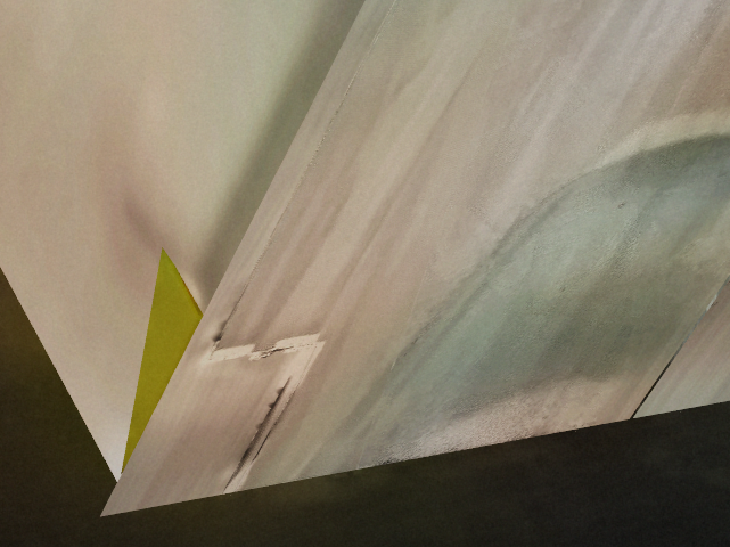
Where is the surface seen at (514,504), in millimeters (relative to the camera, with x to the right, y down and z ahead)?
(170, 263, 3580)

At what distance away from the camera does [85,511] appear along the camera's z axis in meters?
3.354

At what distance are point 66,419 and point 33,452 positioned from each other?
2.55 inches

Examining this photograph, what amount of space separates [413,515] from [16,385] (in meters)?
0.468

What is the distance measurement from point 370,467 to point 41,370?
1.272 ft

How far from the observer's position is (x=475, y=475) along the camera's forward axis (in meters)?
3.587

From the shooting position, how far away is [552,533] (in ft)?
11.717

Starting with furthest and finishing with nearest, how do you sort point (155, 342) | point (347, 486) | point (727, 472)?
point (727, 472)
point (347, 486)
point (155, 342)

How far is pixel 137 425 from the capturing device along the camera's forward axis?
3335mm

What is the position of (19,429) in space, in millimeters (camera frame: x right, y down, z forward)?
(-373, 168, 3394)

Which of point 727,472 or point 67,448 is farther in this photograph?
point 727,472

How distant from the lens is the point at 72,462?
11.123ft

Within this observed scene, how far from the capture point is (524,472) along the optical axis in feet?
11.867

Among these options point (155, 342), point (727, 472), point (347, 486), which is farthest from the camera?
point (727, 472)

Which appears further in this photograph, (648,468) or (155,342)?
(648,468)

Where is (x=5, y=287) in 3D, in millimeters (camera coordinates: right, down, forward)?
(-403, 16, 3517)

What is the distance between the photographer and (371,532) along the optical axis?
11.406 feet

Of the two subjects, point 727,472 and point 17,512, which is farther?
point 727,472

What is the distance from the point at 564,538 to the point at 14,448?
2.117 feet

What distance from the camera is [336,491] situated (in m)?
3.497

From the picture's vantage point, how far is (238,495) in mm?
3443

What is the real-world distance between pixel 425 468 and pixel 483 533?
0.101 meters

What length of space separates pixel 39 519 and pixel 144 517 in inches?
4.68
